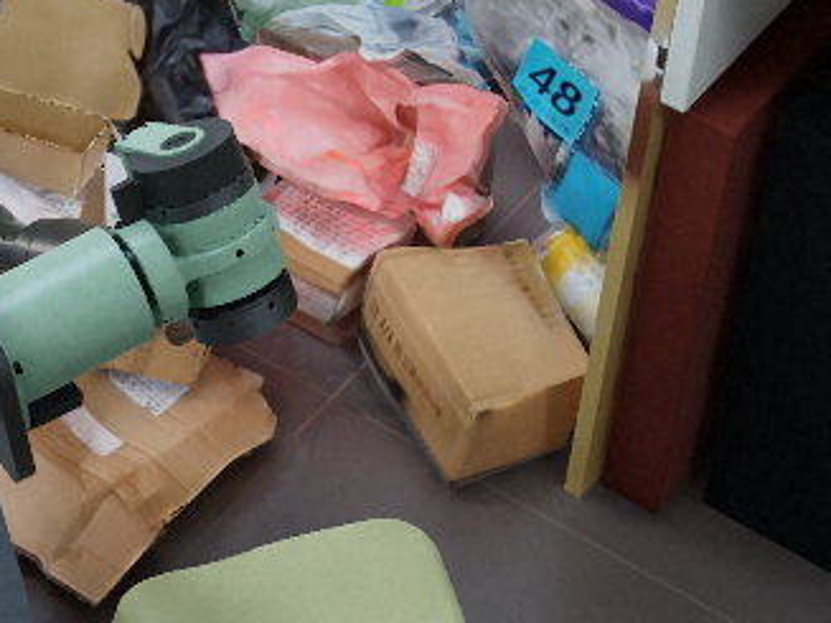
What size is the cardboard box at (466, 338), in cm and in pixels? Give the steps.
Actual size ≈ 22.4 cm
Edge pixels: (417, 246), (530, 459)
Size in pixels = √((530 − 417)² + (459 − 246)²) = 241 px
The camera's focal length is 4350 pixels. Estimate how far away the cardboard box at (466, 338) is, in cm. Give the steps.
Distance from the camera = focal length × actual size ÷ size in pixels = 4350 × 22.4 ÷ 241 = 404.3 cm
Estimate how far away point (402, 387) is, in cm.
402.9
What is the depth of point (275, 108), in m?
4.108
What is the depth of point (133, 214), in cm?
321.3
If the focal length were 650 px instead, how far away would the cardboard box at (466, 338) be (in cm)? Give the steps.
Distance from the camera = focal length × actual size ÷ size in pixels = 650 × 22.4 ÷ 241 = 60.4 cm
